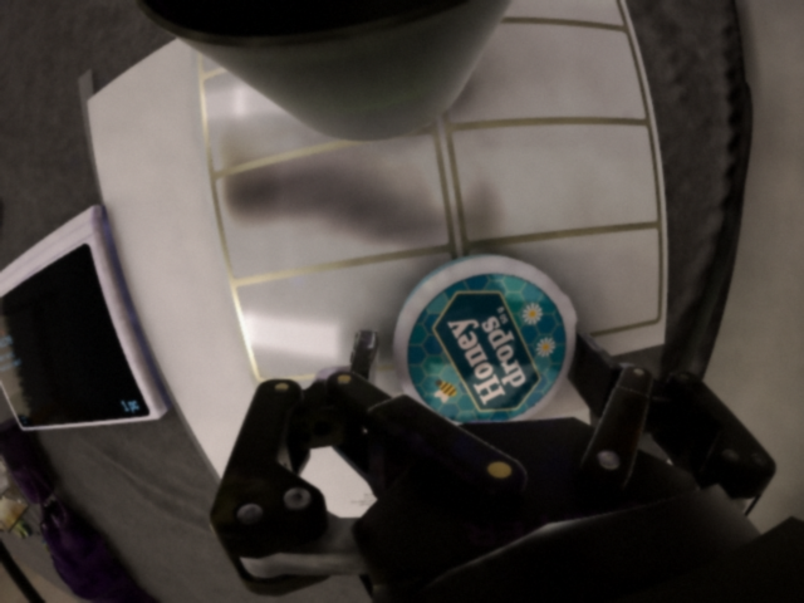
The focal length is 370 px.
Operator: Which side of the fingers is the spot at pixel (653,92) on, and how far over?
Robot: It comes to 3.7 inches to the right.
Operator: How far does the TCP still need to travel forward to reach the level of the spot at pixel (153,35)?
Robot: 0.5 inches more.
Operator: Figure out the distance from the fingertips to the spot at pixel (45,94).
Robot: Around 12.2 inches to the spot at pixel (45,94).
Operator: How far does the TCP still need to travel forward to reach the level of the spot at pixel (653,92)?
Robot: 0.3 inches along the approach axis.
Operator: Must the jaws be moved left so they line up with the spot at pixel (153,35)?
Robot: yes
